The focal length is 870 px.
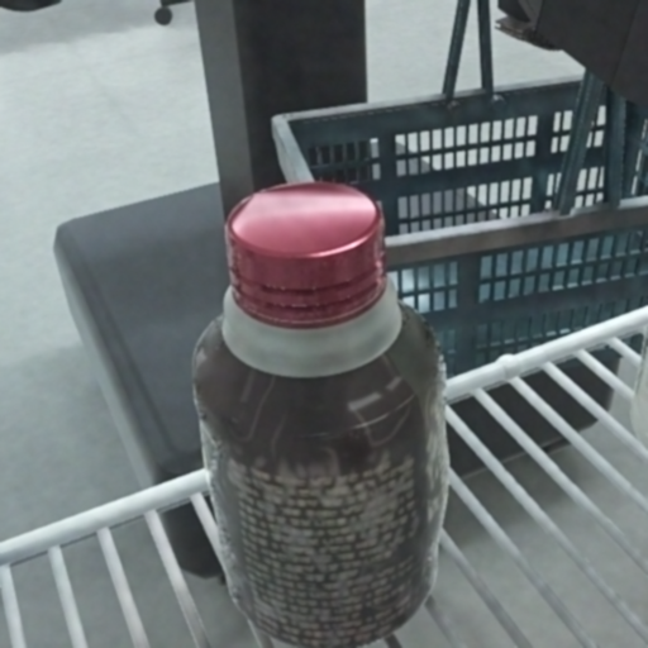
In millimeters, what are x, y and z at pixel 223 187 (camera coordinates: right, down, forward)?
(-129, -175, 1125)

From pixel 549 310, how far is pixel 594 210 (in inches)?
2.97

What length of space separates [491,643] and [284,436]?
2.730 feet

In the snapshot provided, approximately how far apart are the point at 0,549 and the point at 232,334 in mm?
135

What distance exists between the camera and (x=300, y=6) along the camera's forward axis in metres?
0.90

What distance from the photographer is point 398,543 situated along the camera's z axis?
0.742 feet

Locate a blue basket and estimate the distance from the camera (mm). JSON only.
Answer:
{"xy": [600, 251], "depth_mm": 526}

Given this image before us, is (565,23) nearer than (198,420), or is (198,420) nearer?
(565,23)

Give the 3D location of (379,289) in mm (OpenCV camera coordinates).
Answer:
(13, -8, 204)

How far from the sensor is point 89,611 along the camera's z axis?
100.6 cm

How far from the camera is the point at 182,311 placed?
1044mm

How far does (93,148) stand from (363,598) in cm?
195.1

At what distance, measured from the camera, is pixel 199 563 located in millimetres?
903

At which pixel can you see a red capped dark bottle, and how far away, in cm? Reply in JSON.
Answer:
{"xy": [287, 436], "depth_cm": 20.0}

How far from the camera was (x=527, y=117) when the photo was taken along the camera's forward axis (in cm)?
66.7

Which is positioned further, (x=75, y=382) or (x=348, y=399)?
(x=75, y=382)

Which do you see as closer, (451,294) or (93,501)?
(451,294)

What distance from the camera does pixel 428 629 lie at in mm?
962

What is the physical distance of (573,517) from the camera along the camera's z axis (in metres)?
1.08
